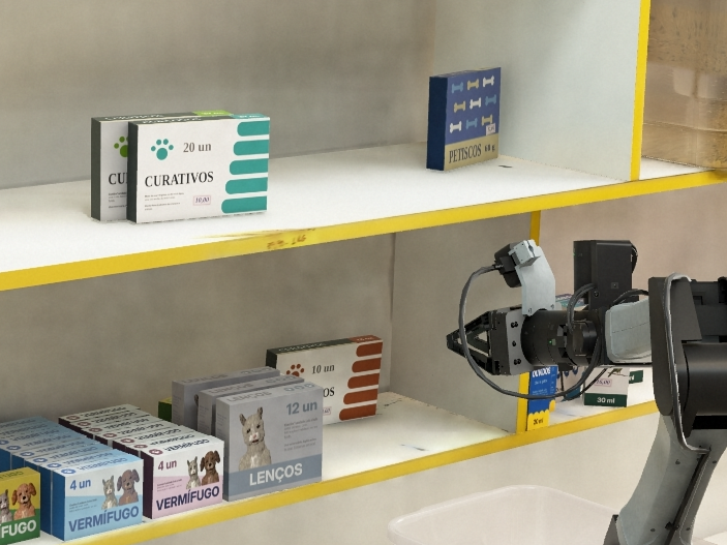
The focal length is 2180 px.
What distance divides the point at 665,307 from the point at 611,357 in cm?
25.3

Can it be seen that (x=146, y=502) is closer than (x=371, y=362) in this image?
Yes

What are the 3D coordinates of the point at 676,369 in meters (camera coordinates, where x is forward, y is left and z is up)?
(1.838, -0.264, -0.082)

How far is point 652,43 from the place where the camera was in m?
2.48

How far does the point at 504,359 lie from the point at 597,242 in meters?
0.16

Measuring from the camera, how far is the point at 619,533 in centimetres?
203.0

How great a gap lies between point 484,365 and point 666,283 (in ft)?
1.44

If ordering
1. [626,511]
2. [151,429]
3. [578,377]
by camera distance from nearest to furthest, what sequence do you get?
1. [626,511]
2. [151,429]
3. [578,377]

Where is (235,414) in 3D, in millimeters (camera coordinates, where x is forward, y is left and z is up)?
(2189, 129, -142)

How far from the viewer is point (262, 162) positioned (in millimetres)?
2111

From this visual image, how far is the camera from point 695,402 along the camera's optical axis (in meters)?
1.85

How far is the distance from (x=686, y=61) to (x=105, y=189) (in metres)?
0.74

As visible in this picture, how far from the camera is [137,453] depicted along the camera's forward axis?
214.6cm

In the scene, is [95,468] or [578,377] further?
[578,377]

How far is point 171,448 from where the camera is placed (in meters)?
2.16

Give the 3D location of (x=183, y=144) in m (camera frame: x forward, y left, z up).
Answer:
(2.058, 0.170, 0.121)

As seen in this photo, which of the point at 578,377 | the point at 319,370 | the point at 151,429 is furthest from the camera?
the point at 578,377

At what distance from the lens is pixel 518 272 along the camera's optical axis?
2.23 m

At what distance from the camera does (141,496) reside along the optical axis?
212.5cm

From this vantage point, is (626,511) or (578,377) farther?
(578,377)

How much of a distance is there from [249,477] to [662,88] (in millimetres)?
674

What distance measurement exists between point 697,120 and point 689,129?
0.069 ft

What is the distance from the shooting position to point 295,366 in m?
2.43
